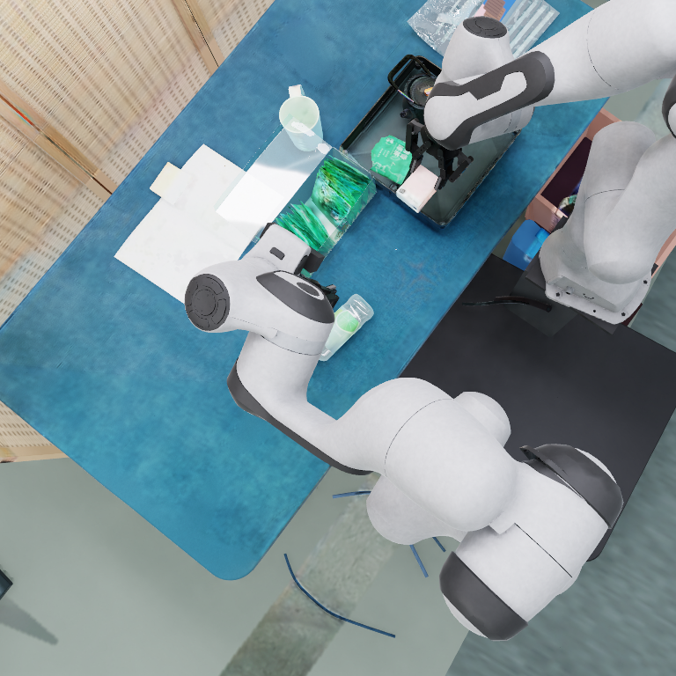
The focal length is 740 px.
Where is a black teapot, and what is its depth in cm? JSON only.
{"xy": [409, 114], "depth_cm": 150.1}
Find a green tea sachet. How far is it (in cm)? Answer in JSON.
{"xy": [384, 157], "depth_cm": 151.8}
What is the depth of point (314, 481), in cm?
142.4
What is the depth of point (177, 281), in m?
1.495
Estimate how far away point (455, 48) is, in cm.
113.7
